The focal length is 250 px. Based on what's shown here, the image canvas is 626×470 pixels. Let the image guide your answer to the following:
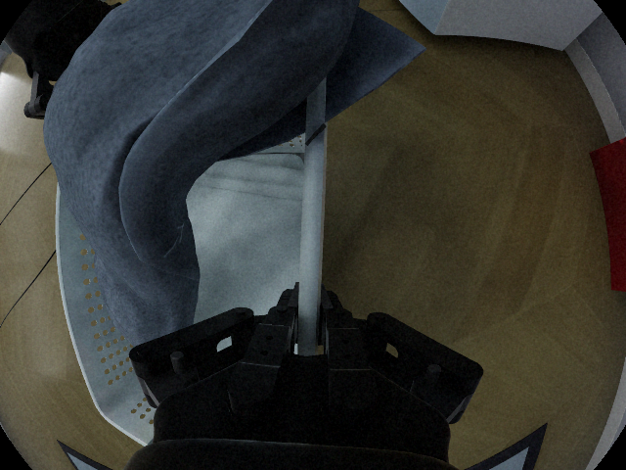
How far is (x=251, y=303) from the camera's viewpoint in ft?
0.870

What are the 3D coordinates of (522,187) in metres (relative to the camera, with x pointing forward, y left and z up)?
(0.405, -0.451, 0.102)

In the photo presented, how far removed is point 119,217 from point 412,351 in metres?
0.120

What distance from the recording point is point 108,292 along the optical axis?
0.424ft

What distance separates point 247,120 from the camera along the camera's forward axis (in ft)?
0.245

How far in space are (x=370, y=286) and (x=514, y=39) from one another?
0.767m

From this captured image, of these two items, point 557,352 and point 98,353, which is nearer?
point 98,353

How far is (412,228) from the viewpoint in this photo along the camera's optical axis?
421 mm

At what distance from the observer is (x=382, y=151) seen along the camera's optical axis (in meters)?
0.431

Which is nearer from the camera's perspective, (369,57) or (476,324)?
(369,57)

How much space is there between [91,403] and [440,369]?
1.003 m

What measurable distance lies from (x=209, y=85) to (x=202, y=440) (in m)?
0.082

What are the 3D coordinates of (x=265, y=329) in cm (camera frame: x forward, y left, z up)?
(8.7, 1.7, -3.5)

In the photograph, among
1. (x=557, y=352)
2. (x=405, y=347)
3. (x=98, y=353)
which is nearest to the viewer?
(x=405, y=347)

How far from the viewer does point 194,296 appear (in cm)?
15.6

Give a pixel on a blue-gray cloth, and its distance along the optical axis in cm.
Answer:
[259,69], 6.1 cm

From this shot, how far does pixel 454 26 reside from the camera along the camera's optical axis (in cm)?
36.5

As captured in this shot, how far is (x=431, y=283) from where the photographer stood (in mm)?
413
